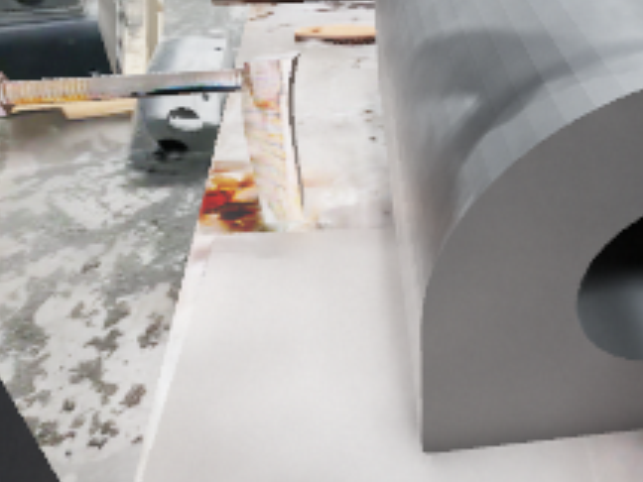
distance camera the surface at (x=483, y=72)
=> 20.5 cm
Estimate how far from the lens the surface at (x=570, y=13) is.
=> 19.4 cm
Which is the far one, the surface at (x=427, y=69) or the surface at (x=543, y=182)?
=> The surface at (x=427, y=69)
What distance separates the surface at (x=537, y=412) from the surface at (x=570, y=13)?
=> 13.8 cm
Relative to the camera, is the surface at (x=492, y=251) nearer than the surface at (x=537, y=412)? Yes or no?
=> Yes
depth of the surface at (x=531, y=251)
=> 18.8 cm
